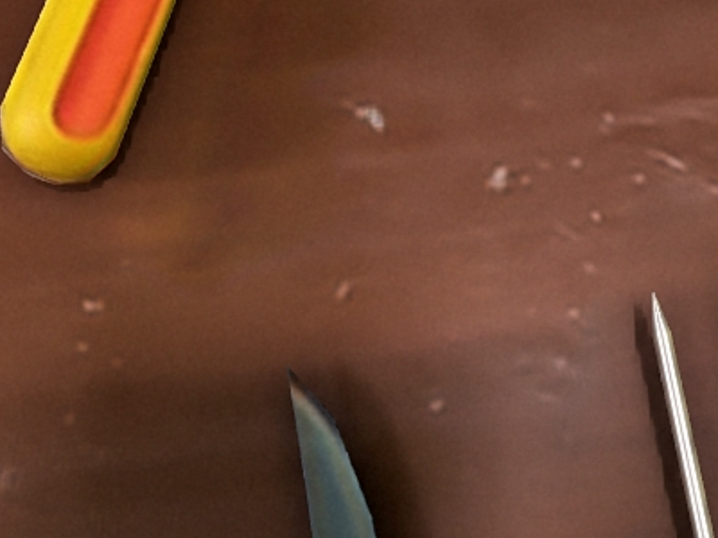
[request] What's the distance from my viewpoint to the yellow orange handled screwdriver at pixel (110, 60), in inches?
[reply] 7.8 in.
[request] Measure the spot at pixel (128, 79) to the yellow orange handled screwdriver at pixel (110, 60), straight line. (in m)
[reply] 0.007 m.
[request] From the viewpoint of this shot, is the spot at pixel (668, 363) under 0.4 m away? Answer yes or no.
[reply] Yes.
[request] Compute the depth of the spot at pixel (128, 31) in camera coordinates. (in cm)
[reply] 20.1 cm.
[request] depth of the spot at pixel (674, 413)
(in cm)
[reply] 20.1 cm.
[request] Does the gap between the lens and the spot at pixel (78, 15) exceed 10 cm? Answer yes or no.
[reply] Yes.
